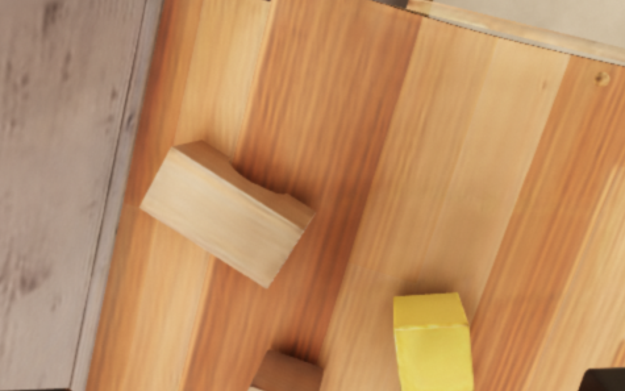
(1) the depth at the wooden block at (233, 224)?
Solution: 186 mm
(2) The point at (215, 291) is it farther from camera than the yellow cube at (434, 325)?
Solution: Yes
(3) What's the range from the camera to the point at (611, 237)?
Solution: 192 mm
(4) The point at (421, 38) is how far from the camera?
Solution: 189 mm
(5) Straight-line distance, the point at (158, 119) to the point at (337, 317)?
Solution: 120 mm
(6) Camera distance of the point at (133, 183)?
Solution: 222 mm
